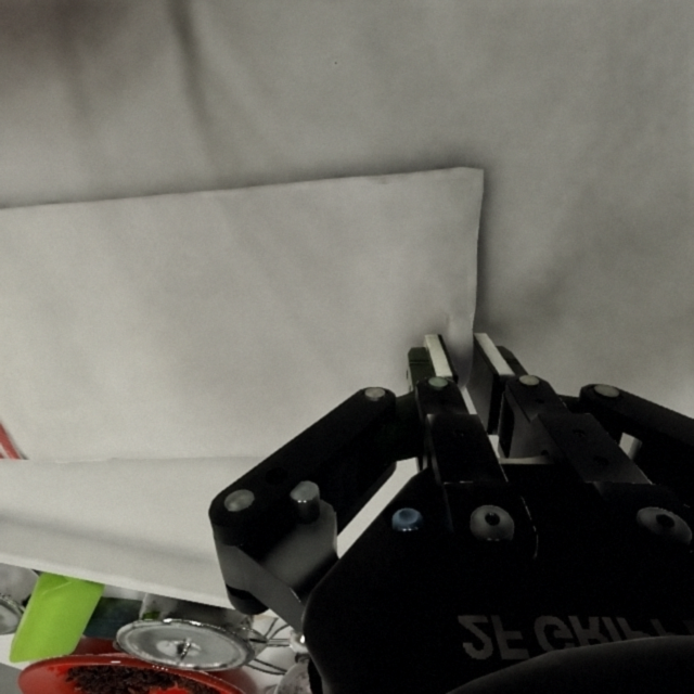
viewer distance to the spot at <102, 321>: 7.2 in
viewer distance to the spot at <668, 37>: 4.8 in
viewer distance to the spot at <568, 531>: 2.9 in
